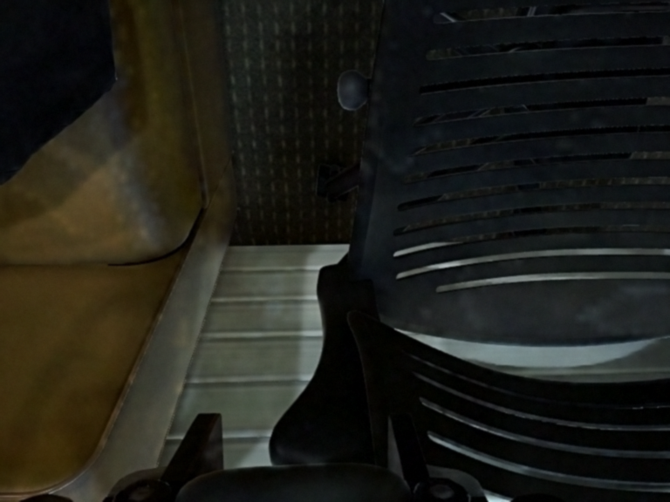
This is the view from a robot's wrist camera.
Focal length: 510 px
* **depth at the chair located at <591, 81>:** 42.1cm
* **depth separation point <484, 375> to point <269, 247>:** 38.9cm
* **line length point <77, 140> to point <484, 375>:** 40.1cm
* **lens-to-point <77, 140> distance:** 43.9cm
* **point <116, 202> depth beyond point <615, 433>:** 8.2cm
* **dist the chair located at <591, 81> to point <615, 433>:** 28.4cm
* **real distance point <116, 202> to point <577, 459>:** 44.0cm
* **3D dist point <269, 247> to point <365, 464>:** 71.6cm
